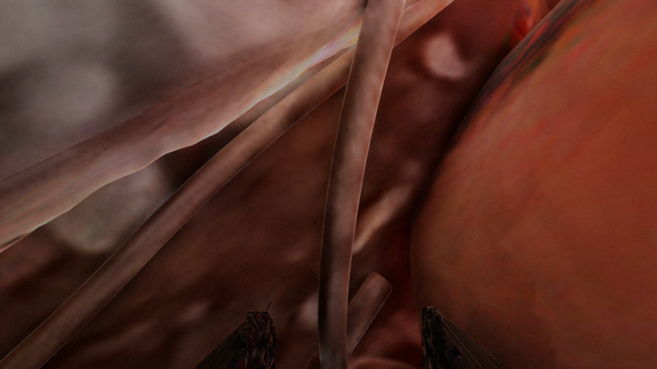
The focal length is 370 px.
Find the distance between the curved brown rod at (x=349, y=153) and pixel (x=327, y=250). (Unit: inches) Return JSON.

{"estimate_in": 0.8}

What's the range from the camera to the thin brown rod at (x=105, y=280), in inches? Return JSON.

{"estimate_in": 2.4}

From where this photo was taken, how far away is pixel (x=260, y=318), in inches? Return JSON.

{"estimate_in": 3.3}

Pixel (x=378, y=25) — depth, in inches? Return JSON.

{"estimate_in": 2.7}

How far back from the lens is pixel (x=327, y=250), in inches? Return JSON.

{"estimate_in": 2.9}

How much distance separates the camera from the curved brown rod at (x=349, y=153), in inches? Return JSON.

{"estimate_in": 2.7}

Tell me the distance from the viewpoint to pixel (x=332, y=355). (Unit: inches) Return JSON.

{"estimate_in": 3.3}

